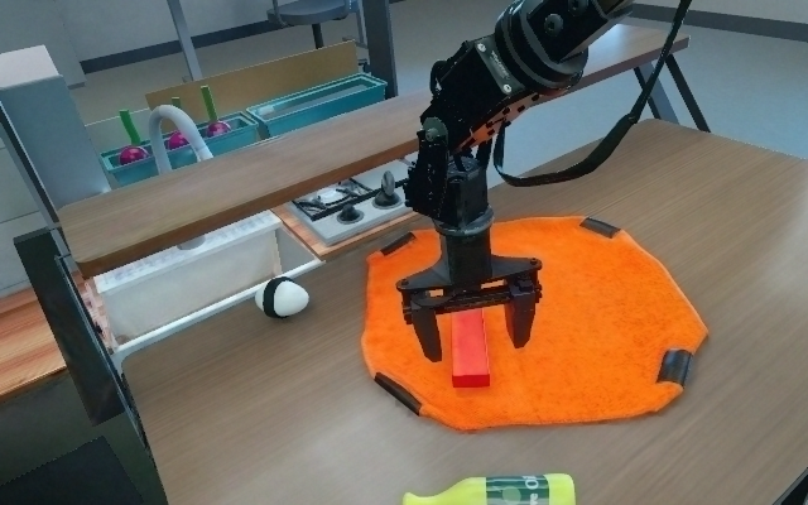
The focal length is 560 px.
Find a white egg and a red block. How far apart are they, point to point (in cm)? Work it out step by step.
White egg: pixel (278, 292), depth ~ 52.0 cm
Red block: pixel (467, 328), depth ~ 47.9 cm
Offset across the image ~ 17.4 cm
Depth offset = 52.0 - 47.9 = 4.1 cm
Straight-line distance = sqrt(offset across the image**2 + depth offset**2) = sqrt(17.4**2 + 4.1**2) = 17.9 cm
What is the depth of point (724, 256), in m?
0.553
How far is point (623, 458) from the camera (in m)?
0.381
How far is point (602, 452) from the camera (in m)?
0.387
